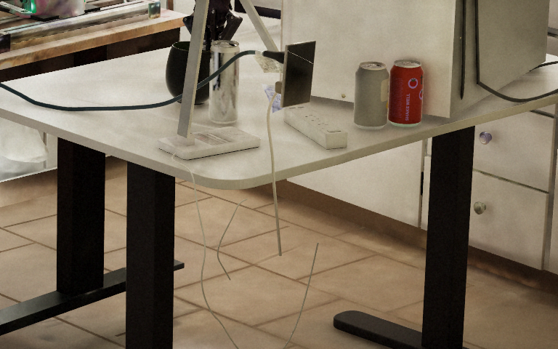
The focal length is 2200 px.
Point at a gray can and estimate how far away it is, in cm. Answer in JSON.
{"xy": [378, 79], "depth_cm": 422.3}
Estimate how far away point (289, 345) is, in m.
5.185
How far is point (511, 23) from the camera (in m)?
4.512
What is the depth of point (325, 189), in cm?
600.4
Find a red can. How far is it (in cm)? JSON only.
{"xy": [399, 98], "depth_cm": 426.2}
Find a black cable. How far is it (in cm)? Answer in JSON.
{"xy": [27, 99], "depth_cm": 436.1}
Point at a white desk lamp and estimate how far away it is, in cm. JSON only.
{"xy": [224, 139], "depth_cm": 411.0}
